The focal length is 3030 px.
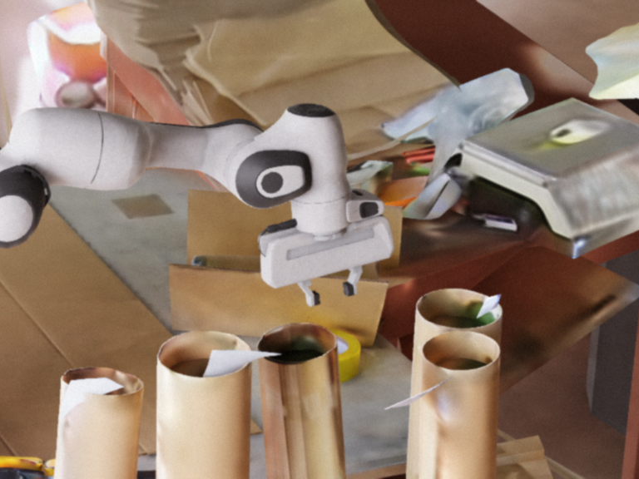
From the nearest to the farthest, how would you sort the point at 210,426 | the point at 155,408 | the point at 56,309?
the point at 210,426 < the point at 155,408 < the point at 56,309

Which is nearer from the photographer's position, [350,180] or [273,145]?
[273,145]

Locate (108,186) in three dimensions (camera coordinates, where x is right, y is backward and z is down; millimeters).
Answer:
(-292, -4207, -73)

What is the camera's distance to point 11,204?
4091 millimetres

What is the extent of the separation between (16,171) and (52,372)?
92.5 cm

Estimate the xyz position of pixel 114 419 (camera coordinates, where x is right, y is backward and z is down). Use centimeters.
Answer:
(-28.7, -424.8, 25.2)

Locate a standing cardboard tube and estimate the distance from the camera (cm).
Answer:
(89, 452), 425.9 cm

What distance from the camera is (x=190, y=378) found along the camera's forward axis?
4.210 meters

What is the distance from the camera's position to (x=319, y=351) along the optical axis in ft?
14.724

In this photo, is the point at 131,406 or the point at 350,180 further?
the point at 350,180

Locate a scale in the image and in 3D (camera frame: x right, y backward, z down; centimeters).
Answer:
(588, 160), at (48.3, -543.9, -14.1)

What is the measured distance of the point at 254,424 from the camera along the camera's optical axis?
15.927ft

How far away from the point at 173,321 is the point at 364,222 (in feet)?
2.728

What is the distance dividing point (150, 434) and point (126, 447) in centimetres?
53.3

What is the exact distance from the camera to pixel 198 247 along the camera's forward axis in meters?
5.289

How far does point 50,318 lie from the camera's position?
16.946 feet

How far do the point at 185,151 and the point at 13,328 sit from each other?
881 mm

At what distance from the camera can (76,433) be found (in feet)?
13.972

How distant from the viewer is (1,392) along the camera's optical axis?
491.4 cm
